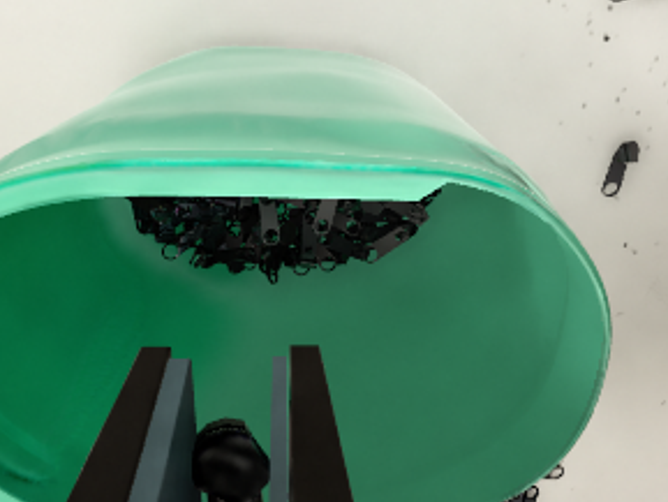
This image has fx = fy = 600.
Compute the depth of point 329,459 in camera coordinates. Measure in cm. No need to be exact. Approx. 7cm
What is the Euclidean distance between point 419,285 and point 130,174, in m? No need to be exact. Approx. 0.19m
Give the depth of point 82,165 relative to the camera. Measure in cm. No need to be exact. Approx. 12cm
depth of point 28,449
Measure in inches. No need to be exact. Approx. 7in
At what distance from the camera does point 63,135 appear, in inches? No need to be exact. Approx. 6in
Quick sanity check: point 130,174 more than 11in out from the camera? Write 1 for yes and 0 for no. 0
